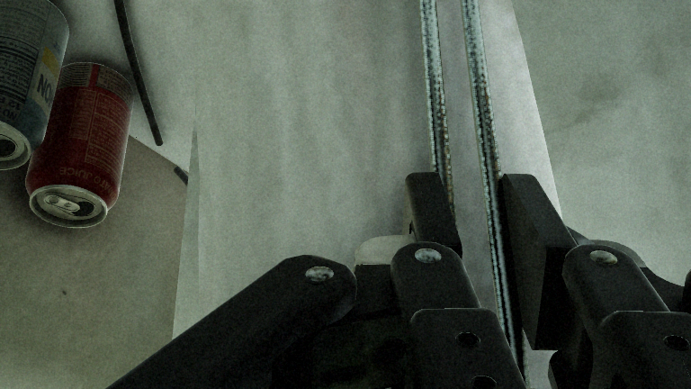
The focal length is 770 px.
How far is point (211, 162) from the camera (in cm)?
21.0
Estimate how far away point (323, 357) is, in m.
0.12
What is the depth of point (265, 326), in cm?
10.8
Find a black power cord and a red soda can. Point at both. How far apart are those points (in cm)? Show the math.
Black power cord: at (121, 15), depth ≈ 55.7 cm
Red soda can: at (82, 108), depth ≈ 57.1 cm
Offset in the image plane ≈ 7.4 cm
Depth offset = 57.1 − 55.7 = 1.4 cm
Distance = √(offset in the image plane² + depth offset²) = √(7.4² + 1.4²) = 7.5 cm
